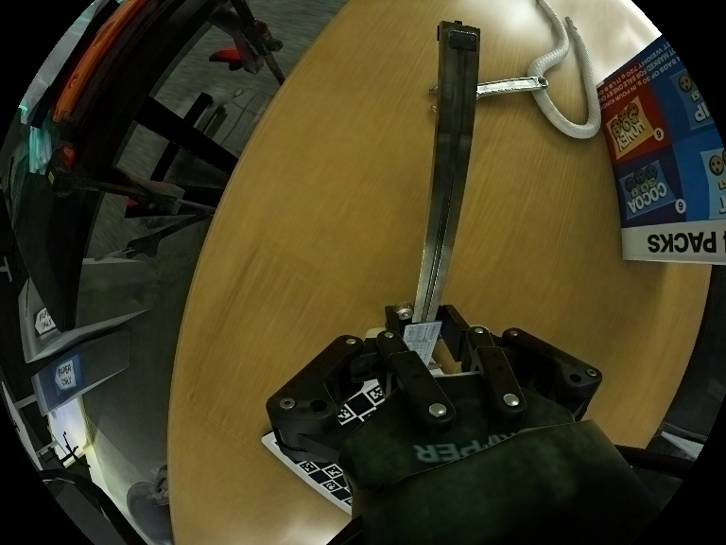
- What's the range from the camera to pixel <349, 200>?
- Around 221 mm.
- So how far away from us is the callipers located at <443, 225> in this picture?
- Around 120 mm.
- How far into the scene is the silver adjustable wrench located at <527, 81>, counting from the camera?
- Around 190 mm.
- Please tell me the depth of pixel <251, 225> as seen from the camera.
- Around 224 mm.
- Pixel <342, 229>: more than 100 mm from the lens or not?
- Yes.
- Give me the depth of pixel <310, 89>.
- Around 214 mm.
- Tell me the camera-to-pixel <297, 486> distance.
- Around 243 mm.
